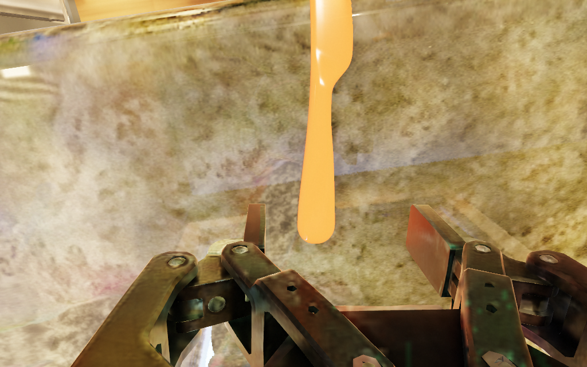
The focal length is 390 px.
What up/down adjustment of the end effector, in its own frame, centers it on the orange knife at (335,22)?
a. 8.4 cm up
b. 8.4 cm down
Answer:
a
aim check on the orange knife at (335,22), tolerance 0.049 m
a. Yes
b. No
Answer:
b
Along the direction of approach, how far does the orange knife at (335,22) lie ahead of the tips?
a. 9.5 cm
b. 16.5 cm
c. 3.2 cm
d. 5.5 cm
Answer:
d
